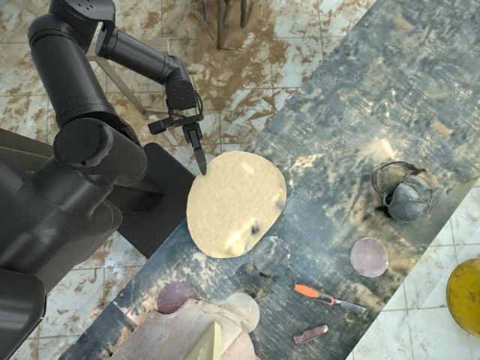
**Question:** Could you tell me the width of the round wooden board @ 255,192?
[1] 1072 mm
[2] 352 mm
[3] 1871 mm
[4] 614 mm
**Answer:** 2

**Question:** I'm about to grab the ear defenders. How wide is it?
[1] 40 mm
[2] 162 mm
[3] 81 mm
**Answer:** 2

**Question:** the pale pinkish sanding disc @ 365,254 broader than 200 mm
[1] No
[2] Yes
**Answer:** 1

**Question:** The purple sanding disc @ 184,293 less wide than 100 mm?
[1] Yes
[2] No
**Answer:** 1

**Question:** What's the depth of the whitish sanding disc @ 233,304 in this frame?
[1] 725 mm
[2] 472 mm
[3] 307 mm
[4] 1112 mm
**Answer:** 1

